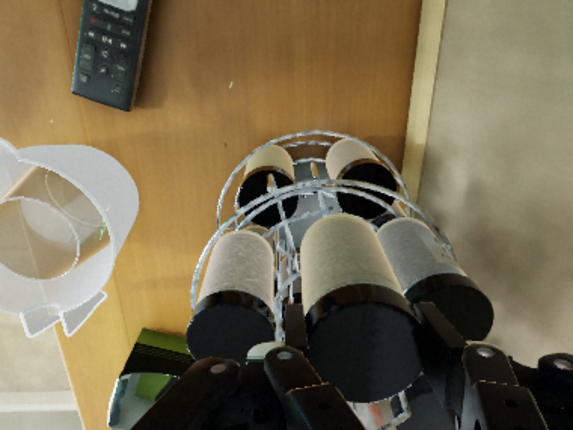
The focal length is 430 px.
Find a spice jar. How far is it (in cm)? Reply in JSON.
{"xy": [237, 251], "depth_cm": 25.5}
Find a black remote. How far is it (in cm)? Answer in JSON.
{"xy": [118, 61], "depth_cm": 34.6}
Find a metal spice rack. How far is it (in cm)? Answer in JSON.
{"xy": [308, 177], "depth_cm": 41.2}
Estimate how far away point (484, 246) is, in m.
0.28
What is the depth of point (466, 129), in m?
0.30
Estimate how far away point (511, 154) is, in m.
0.25
